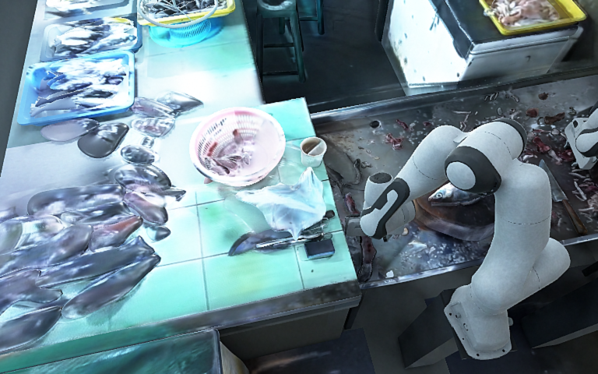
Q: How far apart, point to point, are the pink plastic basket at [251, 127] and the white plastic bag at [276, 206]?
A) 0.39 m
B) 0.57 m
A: A)
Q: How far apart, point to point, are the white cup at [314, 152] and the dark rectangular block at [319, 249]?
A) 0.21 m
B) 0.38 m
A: B)
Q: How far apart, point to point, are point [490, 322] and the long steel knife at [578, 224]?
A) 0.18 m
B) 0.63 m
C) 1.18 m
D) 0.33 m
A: B)
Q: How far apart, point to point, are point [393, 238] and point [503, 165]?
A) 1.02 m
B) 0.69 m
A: B)
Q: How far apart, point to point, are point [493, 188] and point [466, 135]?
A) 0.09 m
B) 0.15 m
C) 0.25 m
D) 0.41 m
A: B)
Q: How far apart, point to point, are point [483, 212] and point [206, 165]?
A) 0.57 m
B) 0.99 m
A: B)
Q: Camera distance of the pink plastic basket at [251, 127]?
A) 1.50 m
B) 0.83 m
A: A)
